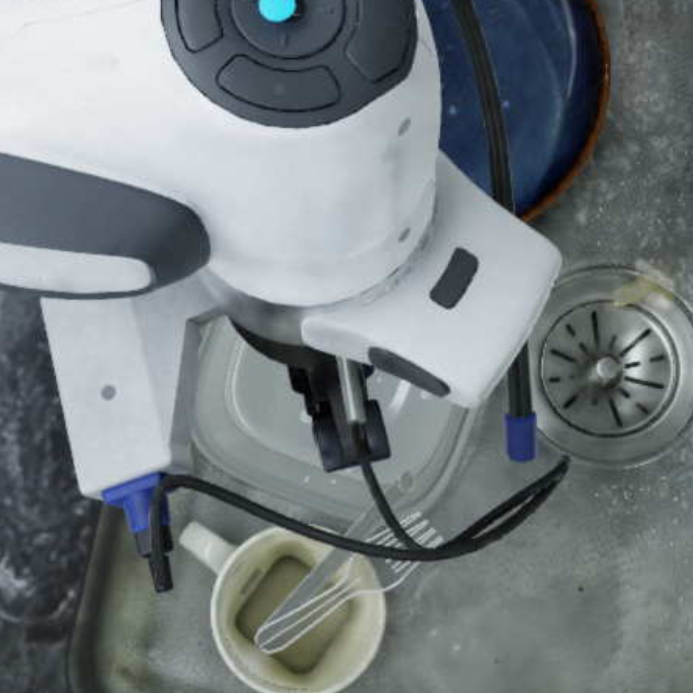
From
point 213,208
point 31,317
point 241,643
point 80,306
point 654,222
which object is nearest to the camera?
point 213,208

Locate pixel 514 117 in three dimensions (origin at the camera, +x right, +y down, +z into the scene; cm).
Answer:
(10.1, -13.8, 113.5)

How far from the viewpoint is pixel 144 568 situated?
1097 millimetres

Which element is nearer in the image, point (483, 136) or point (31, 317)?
point (31, 317)

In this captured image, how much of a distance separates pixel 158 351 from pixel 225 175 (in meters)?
0.146

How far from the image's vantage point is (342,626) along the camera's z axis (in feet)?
3.594

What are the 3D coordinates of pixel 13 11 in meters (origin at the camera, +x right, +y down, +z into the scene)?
(-0.096, -0.096, 0.541)

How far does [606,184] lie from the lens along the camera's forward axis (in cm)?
114.7

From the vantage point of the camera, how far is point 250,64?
1.656 ft

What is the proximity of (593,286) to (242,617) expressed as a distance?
0.953 feet

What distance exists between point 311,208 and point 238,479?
1.915 feet

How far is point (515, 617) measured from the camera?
3.637ft

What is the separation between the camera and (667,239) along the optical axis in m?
1.146

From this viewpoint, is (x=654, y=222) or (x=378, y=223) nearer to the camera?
(x=378, y=223)

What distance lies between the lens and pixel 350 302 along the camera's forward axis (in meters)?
0.627

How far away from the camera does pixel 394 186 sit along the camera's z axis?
55.3 cm

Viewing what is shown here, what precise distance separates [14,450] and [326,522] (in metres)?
0.221

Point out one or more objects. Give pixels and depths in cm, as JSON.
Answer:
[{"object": "fork", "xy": [295, 621], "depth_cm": 104.5}, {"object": "sink drain strainer", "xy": [623, 384], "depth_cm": 115.7}]
